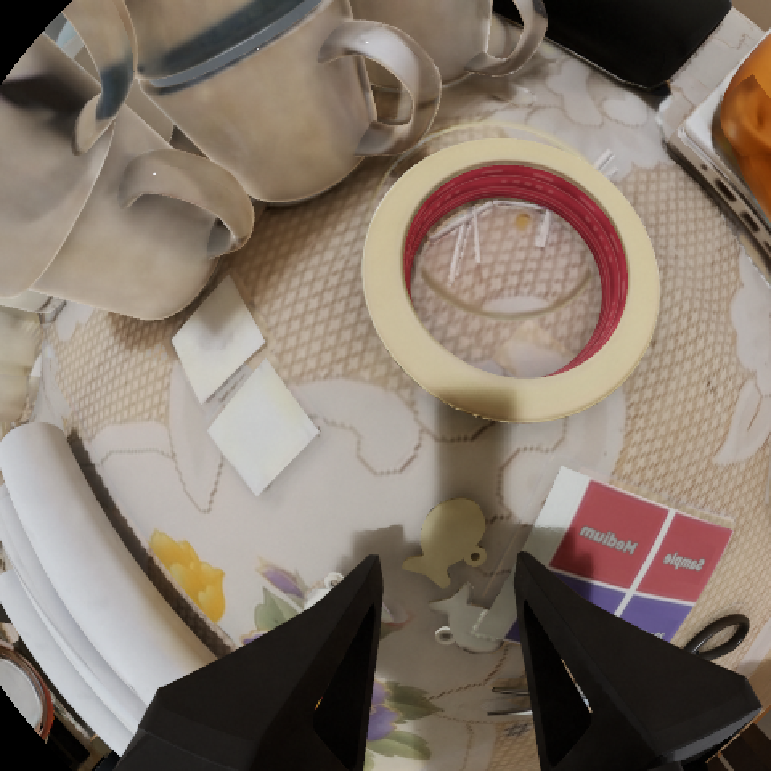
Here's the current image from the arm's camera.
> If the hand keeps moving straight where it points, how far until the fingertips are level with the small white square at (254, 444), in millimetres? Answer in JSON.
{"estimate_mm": 47}
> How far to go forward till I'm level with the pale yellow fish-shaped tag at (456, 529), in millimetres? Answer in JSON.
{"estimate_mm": 35}
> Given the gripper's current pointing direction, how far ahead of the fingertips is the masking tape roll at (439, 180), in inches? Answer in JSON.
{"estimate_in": 2.1}
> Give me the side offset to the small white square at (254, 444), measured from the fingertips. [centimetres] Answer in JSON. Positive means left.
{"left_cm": 8.1}
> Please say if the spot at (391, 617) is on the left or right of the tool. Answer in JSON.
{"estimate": "left"}
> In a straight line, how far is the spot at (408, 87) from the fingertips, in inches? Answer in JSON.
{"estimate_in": 5.8}
